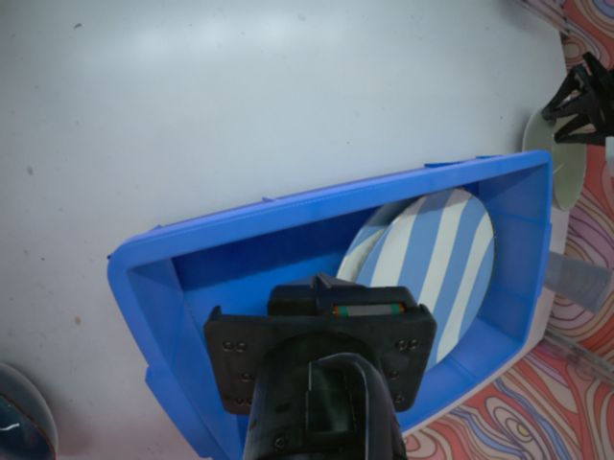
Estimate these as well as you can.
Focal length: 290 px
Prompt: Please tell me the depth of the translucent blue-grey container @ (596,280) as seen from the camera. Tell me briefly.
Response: Somewhere near 0.302 metres.

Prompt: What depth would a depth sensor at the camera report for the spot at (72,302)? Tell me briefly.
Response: Looks like 0.193 metres.

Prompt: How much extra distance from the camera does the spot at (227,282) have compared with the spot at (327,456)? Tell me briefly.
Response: The spot at (227,282) is farther by 0.173 metres.

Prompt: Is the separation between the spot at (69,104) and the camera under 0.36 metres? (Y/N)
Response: Y.

